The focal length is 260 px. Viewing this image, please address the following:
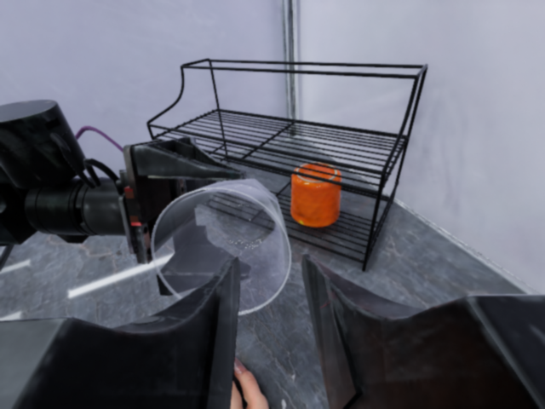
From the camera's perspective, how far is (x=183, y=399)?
0.07 meters

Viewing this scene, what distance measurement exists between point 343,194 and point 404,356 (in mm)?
531

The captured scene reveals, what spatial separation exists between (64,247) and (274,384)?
447 millimetres

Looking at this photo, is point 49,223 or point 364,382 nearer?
point 364,382

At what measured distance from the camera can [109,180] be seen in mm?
244

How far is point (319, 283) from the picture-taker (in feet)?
0.38

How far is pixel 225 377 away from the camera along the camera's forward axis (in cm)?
10.0

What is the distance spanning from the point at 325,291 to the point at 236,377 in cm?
24.7

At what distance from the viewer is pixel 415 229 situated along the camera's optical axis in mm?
465

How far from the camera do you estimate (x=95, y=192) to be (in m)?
0.23

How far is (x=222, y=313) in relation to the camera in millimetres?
100

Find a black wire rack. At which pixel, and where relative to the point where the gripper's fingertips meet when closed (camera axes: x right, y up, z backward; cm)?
(374, 235), offset (15.0, -1.9, -24.5)

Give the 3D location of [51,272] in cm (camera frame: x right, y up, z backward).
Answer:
(-36.6, -11.2, -43.8)

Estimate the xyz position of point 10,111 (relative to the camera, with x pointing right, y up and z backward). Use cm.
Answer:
(-20.4, 7.3, -20.6)

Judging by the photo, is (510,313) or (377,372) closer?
(510,313)

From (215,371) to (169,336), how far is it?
0.119ft

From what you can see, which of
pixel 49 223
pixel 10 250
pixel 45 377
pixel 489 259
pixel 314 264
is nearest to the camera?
pixel 45 377

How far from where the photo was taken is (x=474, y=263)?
0.40 meters
